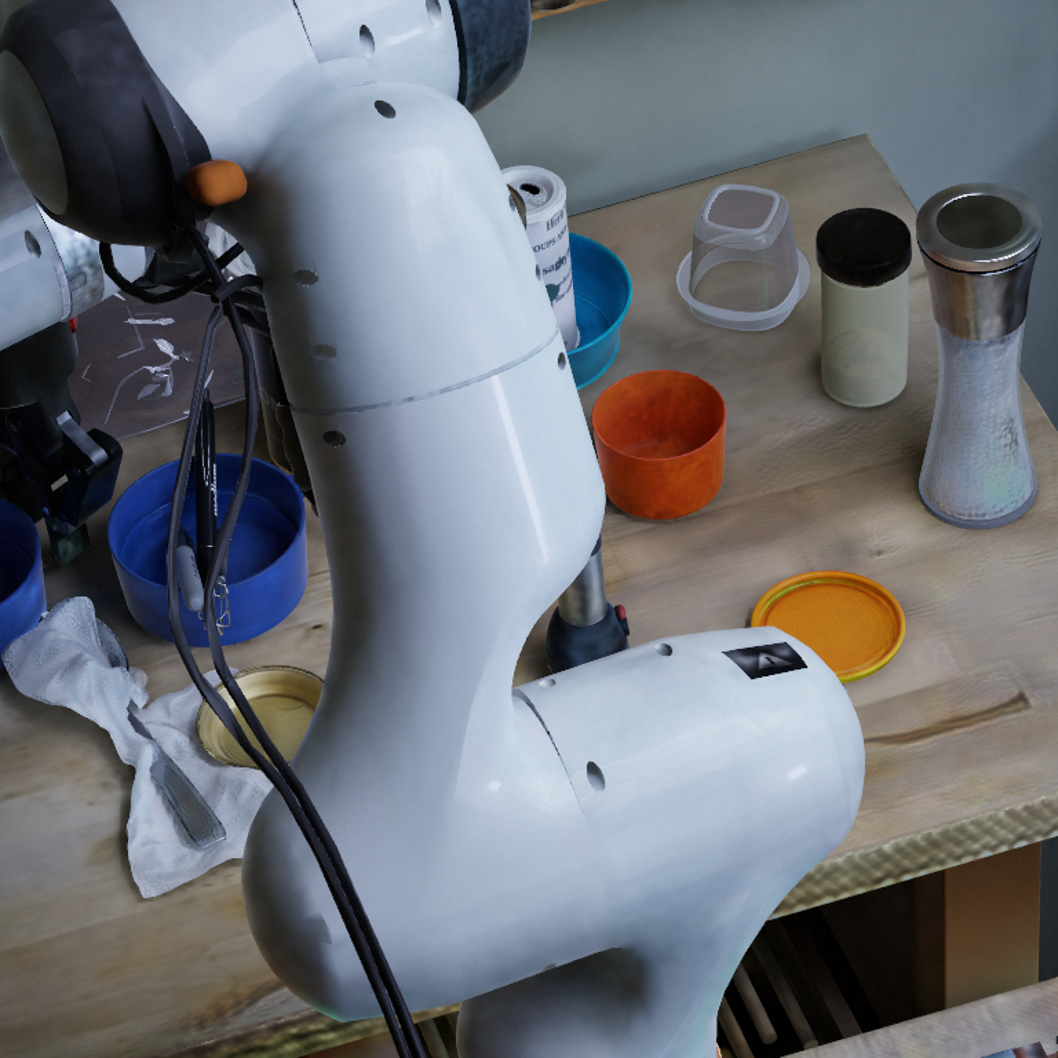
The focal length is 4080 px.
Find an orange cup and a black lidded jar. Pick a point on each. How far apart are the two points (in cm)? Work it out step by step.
Orange cup: at (655, 464), depth ≈ 217.2 cm
Black lidded jar: at (852, 334), depth ≈ 222.0 cm
Difference in the image plane ≈ 13.2 cm
Depth difference = 222.0 − 217.2 = 4.8 cm
Straight-line distance = √(difference in the image plane² + depth difference²) = √(13.2² + 4.8²) = 14.0 cm
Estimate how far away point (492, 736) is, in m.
1.548
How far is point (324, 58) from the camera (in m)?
1.564
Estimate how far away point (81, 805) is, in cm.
210.3
